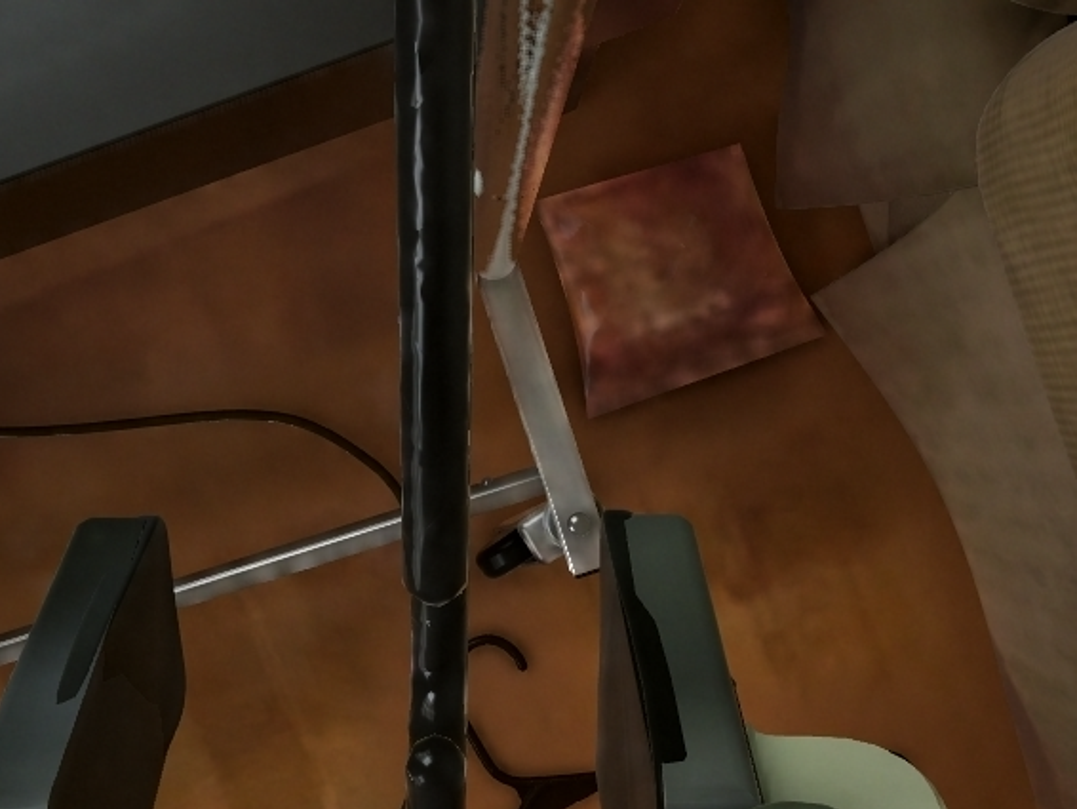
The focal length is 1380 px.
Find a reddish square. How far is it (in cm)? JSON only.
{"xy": [674, 259], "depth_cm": 82.6}
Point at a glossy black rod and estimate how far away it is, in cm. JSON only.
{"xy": [440, 503], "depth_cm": 13.5}
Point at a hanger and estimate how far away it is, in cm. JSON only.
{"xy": [567, 790], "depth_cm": 87.8}
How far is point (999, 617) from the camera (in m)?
0.824
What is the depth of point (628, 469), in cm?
87.5
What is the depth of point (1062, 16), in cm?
53.8
